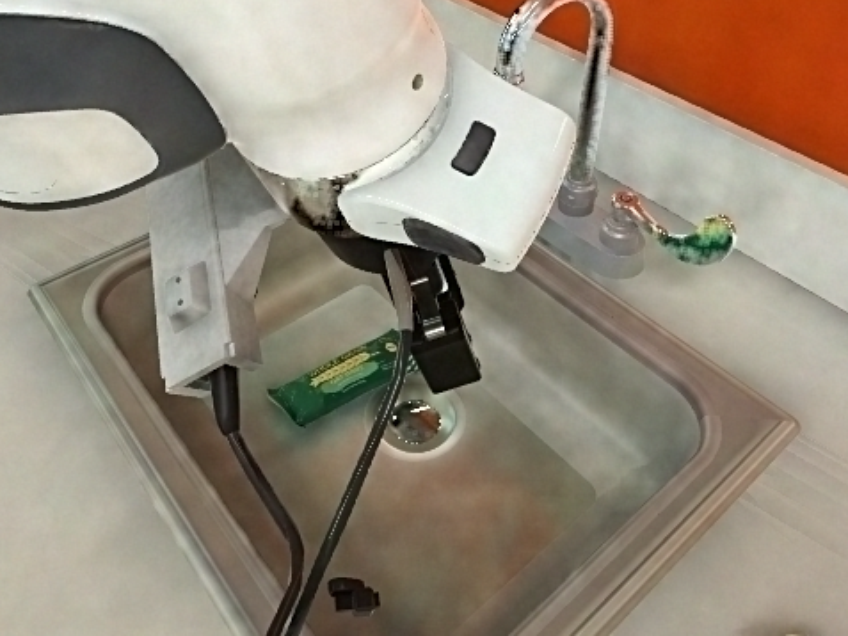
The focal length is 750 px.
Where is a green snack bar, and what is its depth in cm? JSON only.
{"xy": [336, 388], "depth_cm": 64.7}
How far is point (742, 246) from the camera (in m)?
0.65
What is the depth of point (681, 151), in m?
0.66
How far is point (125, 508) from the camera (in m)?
0.47
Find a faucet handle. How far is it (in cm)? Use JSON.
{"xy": [708, 244], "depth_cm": 53.1}
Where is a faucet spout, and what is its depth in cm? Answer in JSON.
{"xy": [514, 36], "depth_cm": 50.4}
